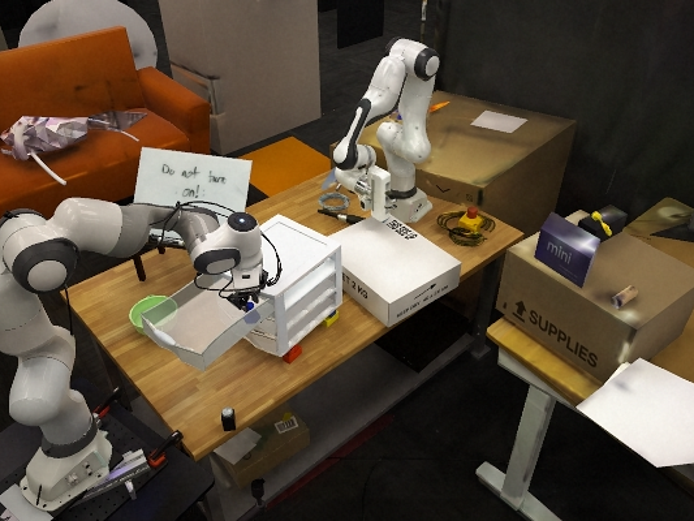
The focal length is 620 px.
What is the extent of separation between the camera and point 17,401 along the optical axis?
1.307 m

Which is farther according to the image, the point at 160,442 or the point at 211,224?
the point at 160,442

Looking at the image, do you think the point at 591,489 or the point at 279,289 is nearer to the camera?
the point at 279,289

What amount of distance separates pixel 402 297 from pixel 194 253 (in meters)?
0.797

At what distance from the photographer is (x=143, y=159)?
2.157 meters

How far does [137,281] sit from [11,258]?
1.092 metres

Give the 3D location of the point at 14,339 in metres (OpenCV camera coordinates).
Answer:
(-0.675, 0.160, 1.274)

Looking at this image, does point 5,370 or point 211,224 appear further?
point 5,370

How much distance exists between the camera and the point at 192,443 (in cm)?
173.2

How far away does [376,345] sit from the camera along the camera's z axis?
2.830m

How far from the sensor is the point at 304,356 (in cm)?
198.2

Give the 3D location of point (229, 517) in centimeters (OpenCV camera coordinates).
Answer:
(-41.3, 90.7, 219.1)

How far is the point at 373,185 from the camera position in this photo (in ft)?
7.206

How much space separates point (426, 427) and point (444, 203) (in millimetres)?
960

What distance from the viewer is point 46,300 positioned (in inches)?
128.50

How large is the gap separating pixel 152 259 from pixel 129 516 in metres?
1.053

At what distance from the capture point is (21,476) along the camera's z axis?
5.195 feet
